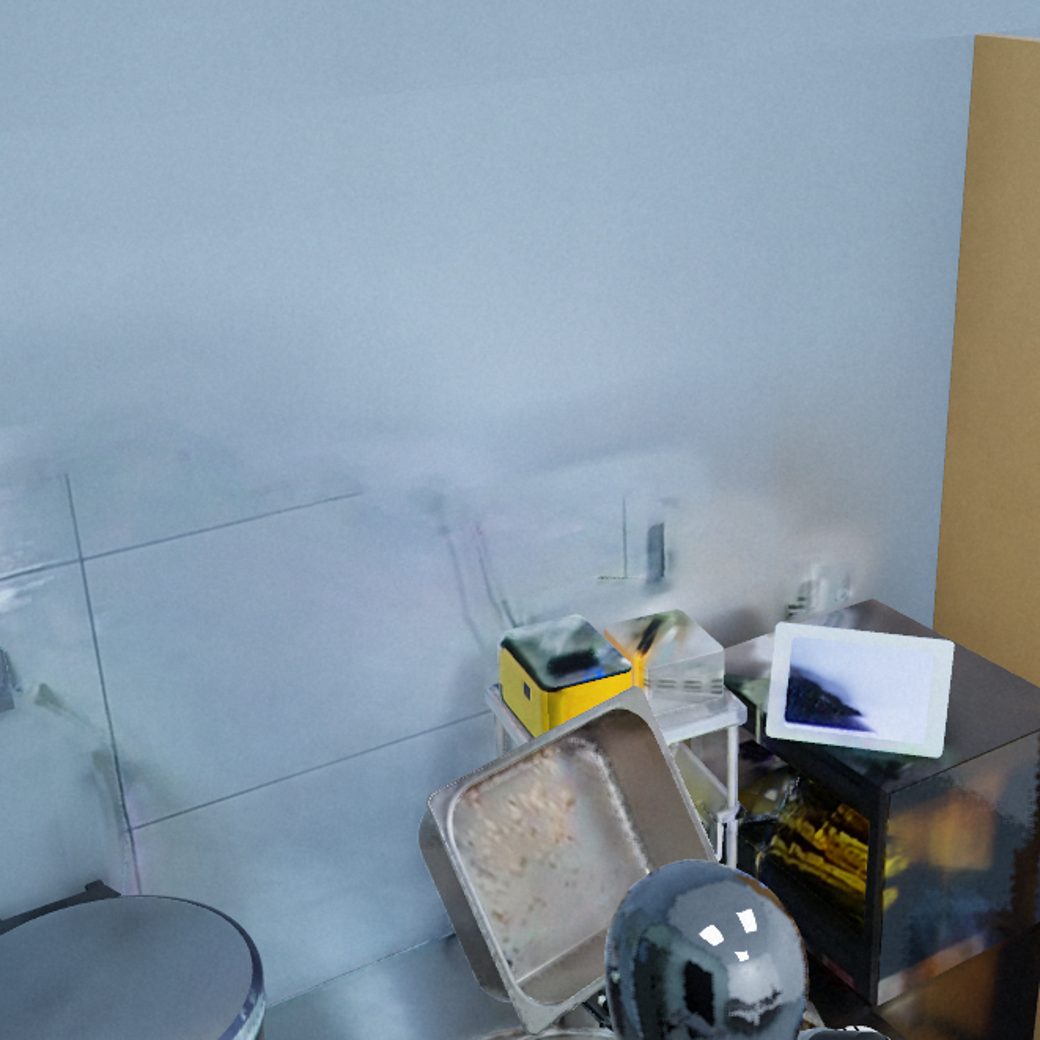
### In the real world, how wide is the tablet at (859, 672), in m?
0.17

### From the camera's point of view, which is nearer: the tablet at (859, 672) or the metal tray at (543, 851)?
metal tray

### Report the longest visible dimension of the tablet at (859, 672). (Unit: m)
0.26

